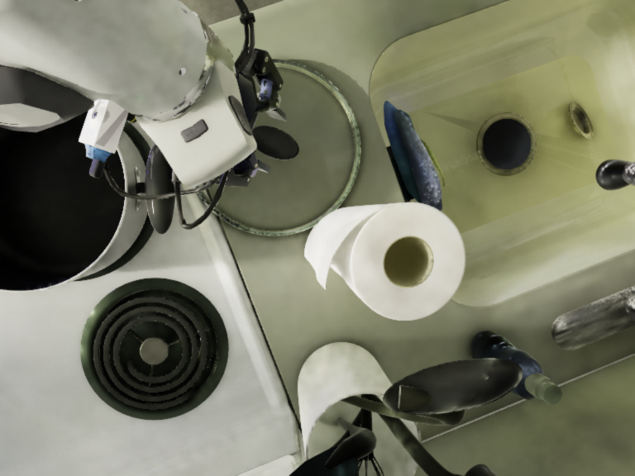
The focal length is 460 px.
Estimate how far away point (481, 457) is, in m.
0.582
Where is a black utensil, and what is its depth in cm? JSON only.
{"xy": [462, 379], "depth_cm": 38.5}
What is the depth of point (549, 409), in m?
0.627
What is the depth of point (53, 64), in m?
0.256
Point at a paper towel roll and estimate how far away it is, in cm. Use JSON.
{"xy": [386, 247], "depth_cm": 34.7}
